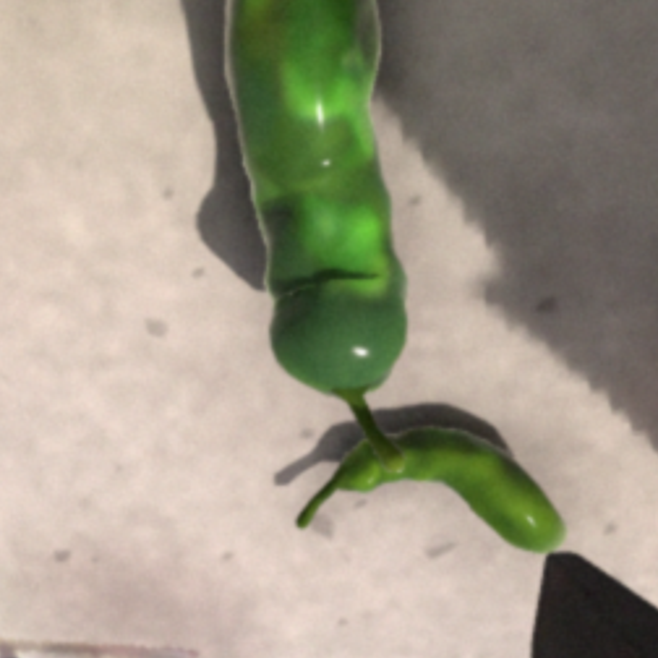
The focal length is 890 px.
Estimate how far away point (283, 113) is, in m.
0.18
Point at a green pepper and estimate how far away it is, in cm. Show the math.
Location: (317, 134)
Edges: (250, 184), (383, 171)
Apparent size = √((383 − 250)² + (184 − 171)²) = 134 px
Actual size ≈ 2.9 cm
Distance = focal length × actual size / apparent size = 890 × 2.9 / 134 = 19.3 cm
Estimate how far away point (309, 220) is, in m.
0.19
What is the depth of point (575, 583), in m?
0.08
